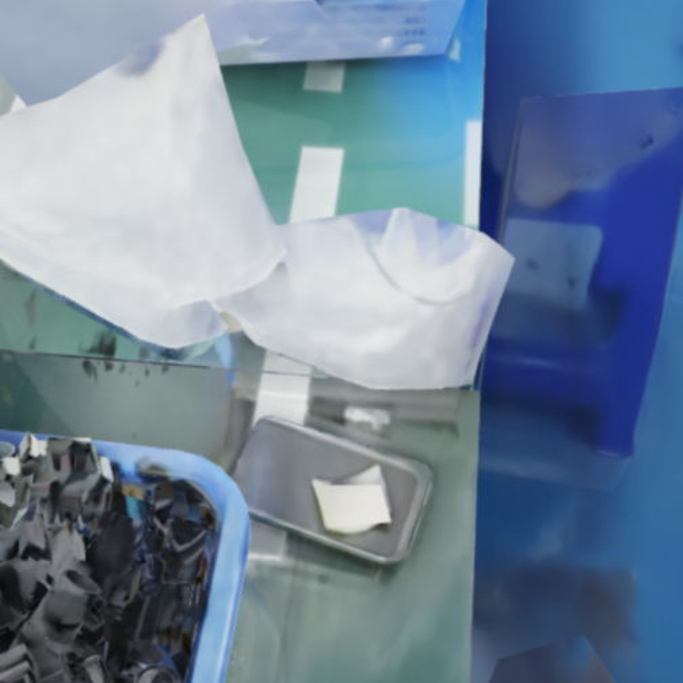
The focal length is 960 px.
Q: Which would the camera see as farther away: the surface at 214,511 or the surface at 300,472?
A: the surface at 300,472
Q: Which would the camera see as farther away: the surface at 397,235 or the surface at 361,53?
A: the surface at 361,53
Q: Which would the camera see as farther away: the surface at 144,344 or the surface at 313,266?
A: the surface at 144,344
Q: Please tell me the depth of the surface at 355,355 as seen from the camera. Measure in meters.
A: 0.69 meters
